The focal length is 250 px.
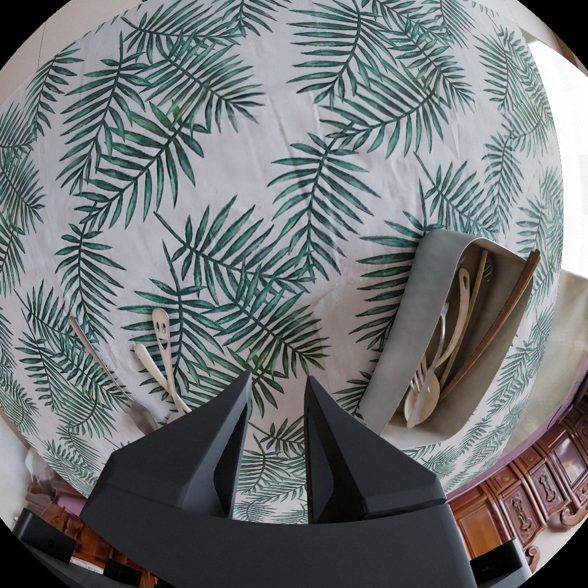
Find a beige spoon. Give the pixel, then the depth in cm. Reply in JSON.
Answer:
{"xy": [465, 294], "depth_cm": 20.6}

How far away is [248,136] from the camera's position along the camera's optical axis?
0.157 m

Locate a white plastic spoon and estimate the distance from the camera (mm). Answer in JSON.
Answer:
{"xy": [161, 378], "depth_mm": 207}

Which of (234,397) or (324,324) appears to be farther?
(324,324)

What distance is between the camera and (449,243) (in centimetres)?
16.2

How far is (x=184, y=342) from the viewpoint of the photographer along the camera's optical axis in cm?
20.5

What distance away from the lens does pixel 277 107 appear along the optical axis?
0.152m

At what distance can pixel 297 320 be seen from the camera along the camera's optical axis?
0.694 ft

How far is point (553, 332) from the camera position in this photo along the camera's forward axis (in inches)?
11.56

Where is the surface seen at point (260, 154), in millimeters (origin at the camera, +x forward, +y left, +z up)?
(164, 24, 101)

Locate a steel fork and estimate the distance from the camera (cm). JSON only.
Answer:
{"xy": [409, 424], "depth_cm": 21.9}

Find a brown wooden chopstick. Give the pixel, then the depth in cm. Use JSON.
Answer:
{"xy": [512, 301], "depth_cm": 17.0}

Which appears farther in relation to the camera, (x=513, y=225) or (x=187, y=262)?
(x=513, y=225)

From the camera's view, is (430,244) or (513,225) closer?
(430,244)

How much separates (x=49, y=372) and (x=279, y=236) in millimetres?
320

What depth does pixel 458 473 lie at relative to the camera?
402 mm

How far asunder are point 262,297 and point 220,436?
0.489 ft

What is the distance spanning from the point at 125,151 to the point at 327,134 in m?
0.157

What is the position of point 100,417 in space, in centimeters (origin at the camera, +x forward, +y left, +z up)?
(22.5, 24.0, -15.3)

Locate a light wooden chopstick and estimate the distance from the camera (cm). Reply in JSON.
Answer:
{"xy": [484, 257], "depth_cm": 20.7}

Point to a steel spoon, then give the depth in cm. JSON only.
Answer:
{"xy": [158, 314], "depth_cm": 18.8}

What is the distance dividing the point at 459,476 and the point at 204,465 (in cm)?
69.2

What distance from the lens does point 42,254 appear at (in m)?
0.157
